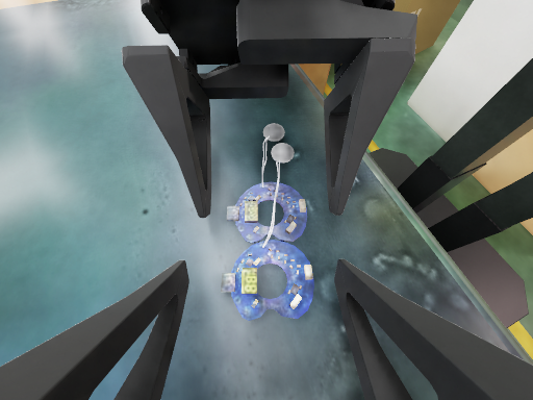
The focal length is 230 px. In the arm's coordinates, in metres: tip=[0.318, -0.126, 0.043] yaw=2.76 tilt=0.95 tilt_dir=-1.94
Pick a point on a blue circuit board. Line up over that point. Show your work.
Blue circuit board: pixel (300, 288)
Spot straight below the gripper: (262, 279)
Offset right in the image ~ 0.022 m
Offset up in the image ~ -0.005 m
Image right, in the arm's axes = (cos(yaw), sin(yaw)) = (cos(2.76), sin(2.76)) = (-0.928, 0.372)
Image up, in the arm's axes = (-sin(yaw), cos(yaw)) = (-0.372, -0.928)
Move = offset right * image right + offset up * image up = 0.022 * (-0.928, 0.372) + (-0.005) * (-0.372, -0.928) = (-0.019, 0.013) m
Target = tip + move = (0.318, -0.126) + (-0.019, 0.013) = (0.299, -0.113) m
Length of the move = sqrt((-0.019)**2 + 0.013**2) = 0.023 m
Lined up before moving (within 0.02 m)? 0.023 >= 0.02, so no
